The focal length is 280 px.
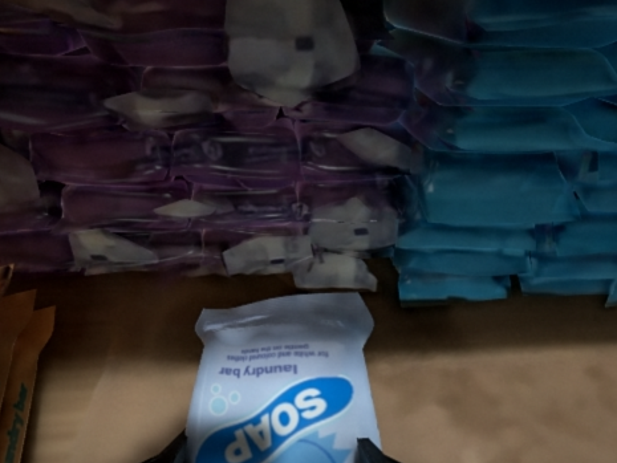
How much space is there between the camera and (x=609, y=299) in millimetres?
254

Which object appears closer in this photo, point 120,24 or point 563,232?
point 120,24

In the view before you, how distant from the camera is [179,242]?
20.4cm

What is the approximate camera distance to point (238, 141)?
0.16 metres

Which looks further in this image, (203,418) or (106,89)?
(106,89)

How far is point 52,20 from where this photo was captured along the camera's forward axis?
11.4cm

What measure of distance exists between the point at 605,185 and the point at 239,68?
224mm

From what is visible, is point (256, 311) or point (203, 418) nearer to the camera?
point (203, 418)

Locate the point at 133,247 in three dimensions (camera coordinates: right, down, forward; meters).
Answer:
(-0.130, 0.011, 0.188)

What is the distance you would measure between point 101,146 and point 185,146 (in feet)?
0.16

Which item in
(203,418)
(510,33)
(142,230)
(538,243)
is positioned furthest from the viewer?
(538,243)

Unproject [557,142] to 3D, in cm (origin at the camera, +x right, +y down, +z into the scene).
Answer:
(12.9, -4.7, 16.4)

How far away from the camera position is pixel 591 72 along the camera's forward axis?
15.3 cm

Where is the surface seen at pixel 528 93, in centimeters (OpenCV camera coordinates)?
(9.8, -6.3, 14.0)

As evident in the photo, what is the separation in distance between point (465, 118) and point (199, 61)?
0.14 m

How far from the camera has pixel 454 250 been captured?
21.6cm

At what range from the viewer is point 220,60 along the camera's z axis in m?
0.14

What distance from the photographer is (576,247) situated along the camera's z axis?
205mm

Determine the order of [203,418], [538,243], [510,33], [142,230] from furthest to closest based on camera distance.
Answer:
[538,243] → [142,230] → [510,33] → [203,418]

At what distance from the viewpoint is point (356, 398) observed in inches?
4.90

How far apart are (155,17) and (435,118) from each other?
0.15 metres

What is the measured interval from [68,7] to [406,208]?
0.21 m

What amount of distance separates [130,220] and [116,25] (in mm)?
107
